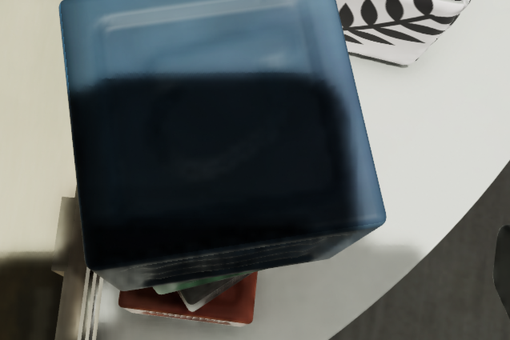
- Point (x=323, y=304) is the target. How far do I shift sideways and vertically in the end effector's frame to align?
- Aligning the claw with point (x=323, y=304) in the gripper frame takes 5.5 cm right and 12.4 cm down.
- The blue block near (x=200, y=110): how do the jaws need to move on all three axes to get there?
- 0.5 cm left, 1.8 cm up and 2.5 cm forward, relative to the hand.
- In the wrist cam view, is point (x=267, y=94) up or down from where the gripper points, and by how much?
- Approximately 2.1 cm up.
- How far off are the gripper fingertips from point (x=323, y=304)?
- Around 23.0 cm, I'd say.
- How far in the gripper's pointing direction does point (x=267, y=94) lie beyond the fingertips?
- Still 2.7 cm.
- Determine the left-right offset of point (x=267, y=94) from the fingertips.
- I'd say 0.7 cm right.
